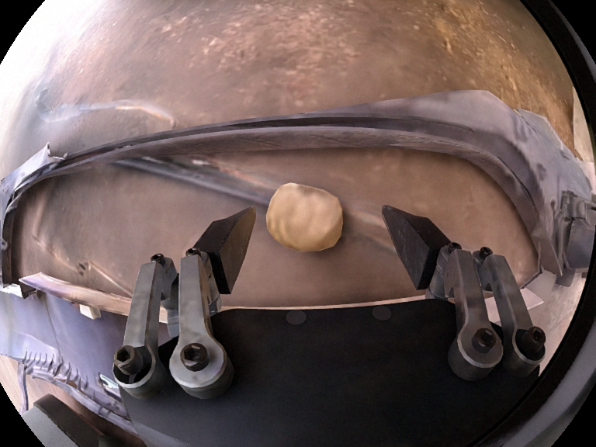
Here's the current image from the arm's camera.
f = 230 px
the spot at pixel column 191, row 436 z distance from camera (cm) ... 2.4
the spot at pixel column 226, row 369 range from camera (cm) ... 3.3
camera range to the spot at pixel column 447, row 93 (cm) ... 11.9
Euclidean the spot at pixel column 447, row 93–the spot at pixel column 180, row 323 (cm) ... 18.5
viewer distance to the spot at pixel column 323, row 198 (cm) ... 15.9
